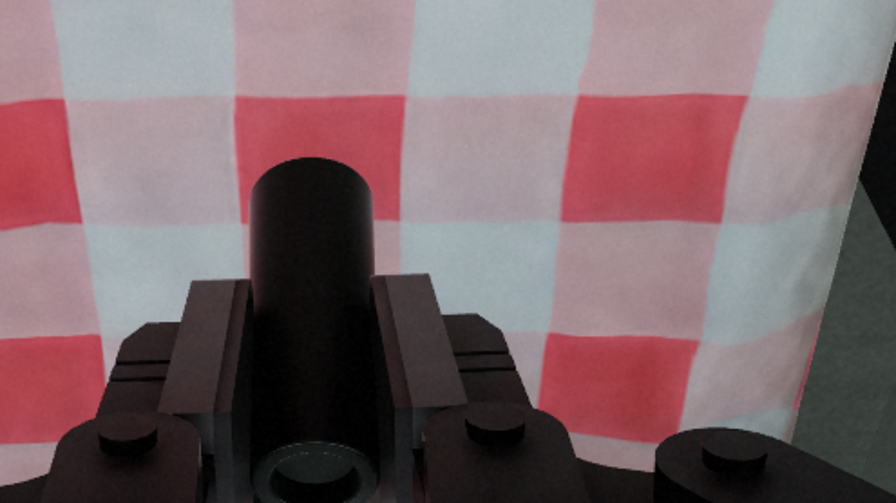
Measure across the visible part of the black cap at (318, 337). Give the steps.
True size ≈ 1.3 cm
Edges: (253, 338), (370, 337)
Size in the image = √((370 - 253)² + (338 - 337)²) = 117 px
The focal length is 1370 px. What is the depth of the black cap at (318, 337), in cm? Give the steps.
Distance = focal length × true size / size in the image = 1370 × 1.3 / 117 = 15.2 cm
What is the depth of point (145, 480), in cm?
10.8
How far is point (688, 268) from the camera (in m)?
0.358
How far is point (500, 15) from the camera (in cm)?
31.2
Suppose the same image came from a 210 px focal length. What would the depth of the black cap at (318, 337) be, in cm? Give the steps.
Distance = focal length × true size / size in the image = 210 × 1.3 / 117 = 2.3 cm
